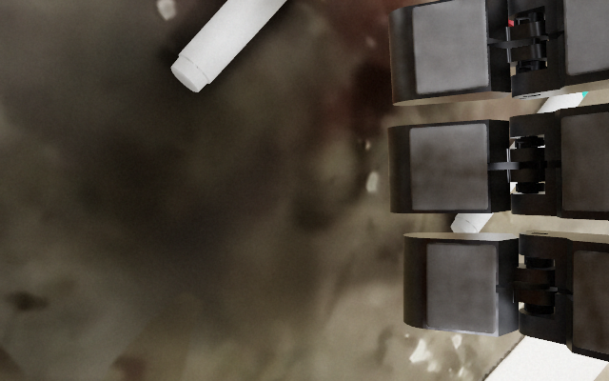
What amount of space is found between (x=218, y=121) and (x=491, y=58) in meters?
0.09

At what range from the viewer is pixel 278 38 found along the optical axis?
15.7cm

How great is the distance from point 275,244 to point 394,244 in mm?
58

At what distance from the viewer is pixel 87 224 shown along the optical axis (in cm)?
14.0

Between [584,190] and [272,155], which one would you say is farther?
[272,155]

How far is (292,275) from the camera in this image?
18.0 centimetres

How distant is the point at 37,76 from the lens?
12.6cm

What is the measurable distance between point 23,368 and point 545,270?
160mm

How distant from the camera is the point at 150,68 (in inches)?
5.50

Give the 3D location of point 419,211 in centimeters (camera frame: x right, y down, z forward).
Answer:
(3.7, 0.7, 14.9)

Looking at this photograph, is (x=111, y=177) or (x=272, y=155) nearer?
(x=111, y=177)

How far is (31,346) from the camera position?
14.0 centimetres

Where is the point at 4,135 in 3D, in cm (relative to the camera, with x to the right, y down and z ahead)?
(-8.1, -1.5, 12.5)

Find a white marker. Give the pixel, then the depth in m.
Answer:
(229, 23), 0.137 m

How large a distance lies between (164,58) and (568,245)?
13.0 cm

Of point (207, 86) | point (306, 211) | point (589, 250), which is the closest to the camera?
point (589, 250)

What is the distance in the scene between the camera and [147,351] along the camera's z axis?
6.20 inches

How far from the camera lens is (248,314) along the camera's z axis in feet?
0.57
